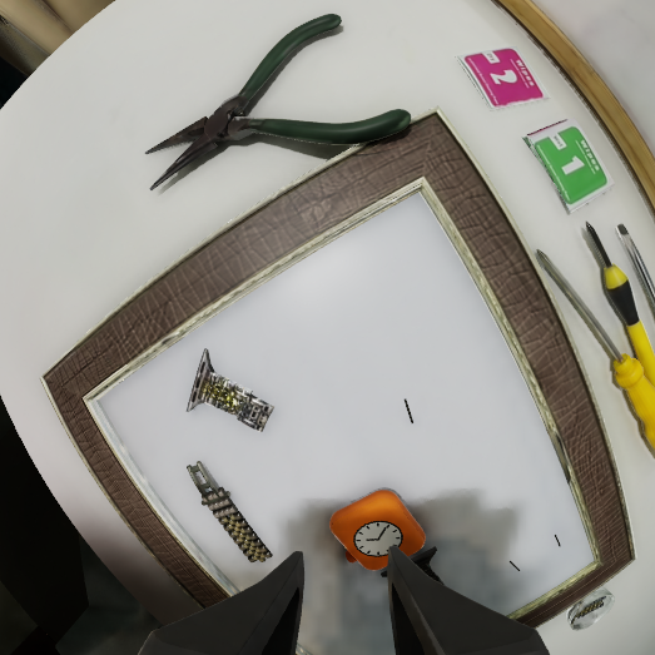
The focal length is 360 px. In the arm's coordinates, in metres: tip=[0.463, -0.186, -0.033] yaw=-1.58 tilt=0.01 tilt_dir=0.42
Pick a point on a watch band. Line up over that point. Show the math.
Watch band: at (231, 392)
Spot straight below the gripper: (347, 517)
Gap right in the picture ≈ -0.051 m
Gap up in the picture ≈ 0.056 m
Picture right, in the arm's axes = (cos(yaw), sin(yaw)) = (cos(-1.58), sin(-1.58)) = (-0.009, -1.000)
Picture up, in the arm's axes = (-sin(yaw), cos(yaw)) = (1.000, -0.009)
Move = gap right × picture right + gap up × picture up = -0.051 × (-0.009, -1.000) + 0.056 × (1.000, -0.009) = (0.056, 0.050) m
Target = tip + move = (0.463, -0.186) + (0.056, 0.050) = (0.519, -0.136) m
Length of the move = √(0.056² + 0.050²) = 0.075 m
Lined up to begin with (within 0.02 m)? 0.075 ≥ 0.02, so no
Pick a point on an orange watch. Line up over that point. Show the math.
Orange watch: at (387, 527)
Spot straight below the gripper: (347, 517)
Gap right in the picture ≈ 0.018 m
Gap up in the picture ≈ -0.006 m
Picture right, in the arm's axes = (cos(yaw), sin(yaw)) = (cos(-1.58), sin(-1.58)) = (-0.009, -1.000)
Picture up, in the arm's axes = (-sin(yaw), cos(yaw)) = (1.000, -0.009)
Move = gap right × picture right + gap up × picture up = 0.018 × (-0.009, -1.000) + (-0.006) × (1.000, -0.009) = (-0.006, -0.018) m
Target = tip + move = (0.463, -0.186) + (-0.006, -0.018) = (0.457, -0.204) m
Length of the move = √((-0.006)² + (-0.018)²) = 0.019 m
Lined up to begin with (within 0.02 m)? 0.019 < 0.02, so yes
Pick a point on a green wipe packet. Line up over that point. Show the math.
Green wipe packet: at (571, 158)
Spot straight below the gripper: (347, 517)
Gap right in the picture ≈ 0.116 m
Gap up in the picture ≈ 0.171 m
Picture right, in the arm's axes = (cos(yaw), sin(yaw)) = (cos(-1.58), sin(-1.58)) = (-0.009, -1.000)
Picture up, in the arm's axes = (-sin(yaw), cos(yaw)) = (1.000, -0.009)
Move = gap right × picture right + gap up × picture up = 0.116 × (-0.009, -1.000) + 0.171 × (1.000, -0.009) = (0.170, -0.118) m
Target = tip + move = (0.463, -0.186) + (0.170, -0.118) = (0.633, -0.304) m
Length of the move = √(0.170² + (-0.118)²) = 0.207 m
Lined up to begin with (within 0.02 m)? 0.207 ≥ 0.02, so no
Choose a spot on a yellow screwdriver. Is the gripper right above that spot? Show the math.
Yellow screwdriver: at (654, 425)
Spot straight below the gripper: (347, 517)
Gap right in the picture ≈ 0.169 m
Gap up in the picture ≈ 0.030 m
Picture right, in the arm's axes = (cos(yaw), sin(yaw)) = (cos(-1.58), sin(-1.58)) = (-0.009, -1.000)
Picture up, in the arm's axes = (-sin(yaw), cos(yaw)) = (1.000, -0.009)
Move = gap right × picture right + gap up × picture up = 0.169 × (-0.009, -1.000) + 0.030 × (1.000, -0.009) = (0.028, -0.169) m
Target = tip + move = (0.463, -0.186) + (0.028, -0.169) = (0.491, -0.355) m
Length of the move = √(0.028² + (-0.169)²) = 0.171 m
Lined up (within 0.02 m)? 0.171 ≥ 0.02, so no
